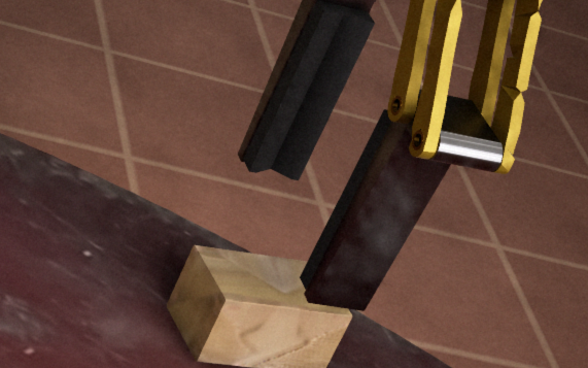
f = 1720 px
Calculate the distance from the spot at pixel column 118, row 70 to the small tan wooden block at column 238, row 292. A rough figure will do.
1.9 metres.
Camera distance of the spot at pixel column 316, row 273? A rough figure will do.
0.6 metres.
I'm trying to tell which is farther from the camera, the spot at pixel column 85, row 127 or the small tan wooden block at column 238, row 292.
The spot at pixel column 85, row 127.
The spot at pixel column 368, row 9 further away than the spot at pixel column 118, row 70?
No.
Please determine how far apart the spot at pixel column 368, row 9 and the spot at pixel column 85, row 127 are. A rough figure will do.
1.8 metres.
